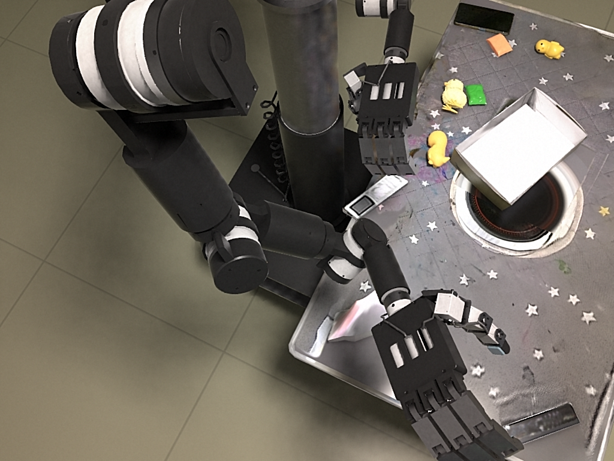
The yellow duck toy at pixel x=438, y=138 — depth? around 4.9 feet
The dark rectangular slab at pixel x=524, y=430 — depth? around 4.1 feet
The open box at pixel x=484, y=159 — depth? around 5.0 feet
